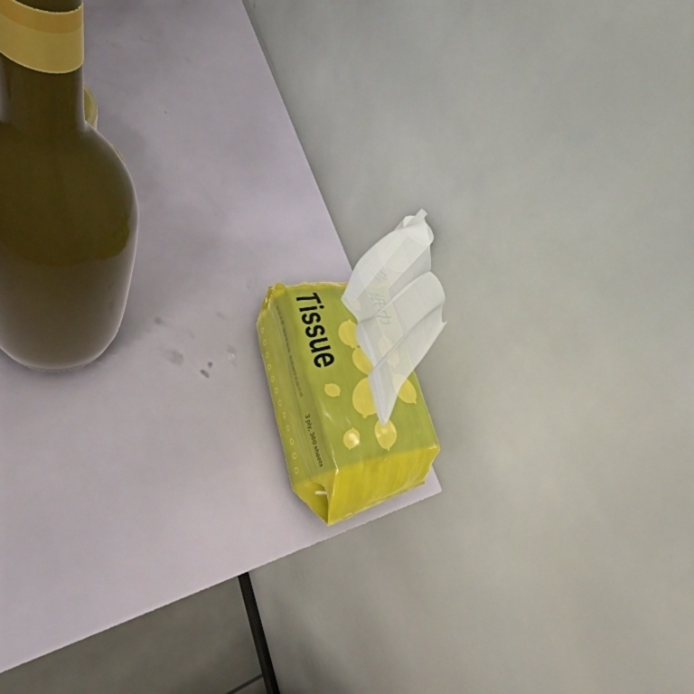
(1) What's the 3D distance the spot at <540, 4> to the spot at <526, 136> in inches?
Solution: Around 3.2 inches
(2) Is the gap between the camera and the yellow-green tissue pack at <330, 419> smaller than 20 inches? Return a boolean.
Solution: True
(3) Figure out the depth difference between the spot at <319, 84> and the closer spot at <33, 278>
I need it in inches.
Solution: Around 12.2 inches
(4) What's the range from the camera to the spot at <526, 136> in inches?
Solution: Around 12.7 inches
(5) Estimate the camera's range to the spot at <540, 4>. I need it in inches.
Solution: Around 12.0 inches
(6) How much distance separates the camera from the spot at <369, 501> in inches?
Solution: Around 13.3 inches
